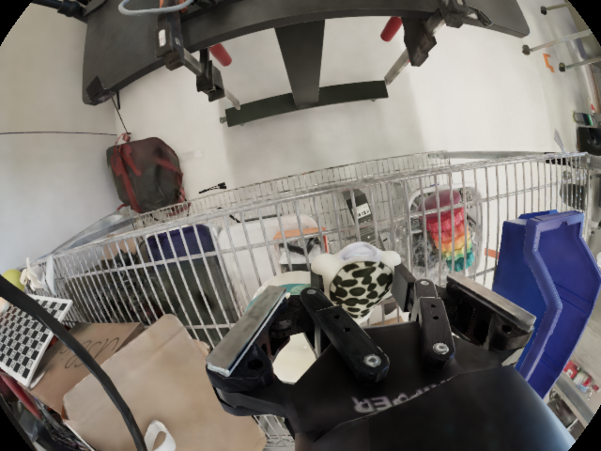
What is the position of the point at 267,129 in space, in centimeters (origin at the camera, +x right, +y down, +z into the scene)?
(-13.2, -38.1, 89.7)

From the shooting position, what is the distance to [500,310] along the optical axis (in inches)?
3.09

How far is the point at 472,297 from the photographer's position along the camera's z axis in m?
0.097

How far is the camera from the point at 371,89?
772 mm

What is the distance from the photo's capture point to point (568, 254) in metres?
0.184

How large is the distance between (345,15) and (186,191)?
3.171 feet

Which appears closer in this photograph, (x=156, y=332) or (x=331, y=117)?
(x=156, y=332)

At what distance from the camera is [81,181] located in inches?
26.57

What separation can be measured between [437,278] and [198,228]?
82.9 centimetres

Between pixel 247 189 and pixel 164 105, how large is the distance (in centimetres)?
56.0

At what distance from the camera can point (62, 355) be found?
21.5 centimetres

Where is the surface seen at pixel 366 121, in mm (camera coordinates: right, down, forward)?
(263, -413, 875)

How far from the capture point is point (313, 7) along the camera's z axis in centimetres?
16.3

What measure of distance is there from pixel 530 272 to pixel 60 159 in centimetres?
126.5

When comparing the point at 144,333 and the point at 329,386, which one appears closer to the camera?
the point at 329,386

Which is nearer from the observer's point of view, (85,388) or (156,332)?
(85,388)

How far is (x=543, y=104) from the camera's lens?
760mm

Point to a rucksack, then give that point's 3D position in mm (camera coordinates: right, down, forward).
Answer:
[135,184], at (-682, -169, 828)
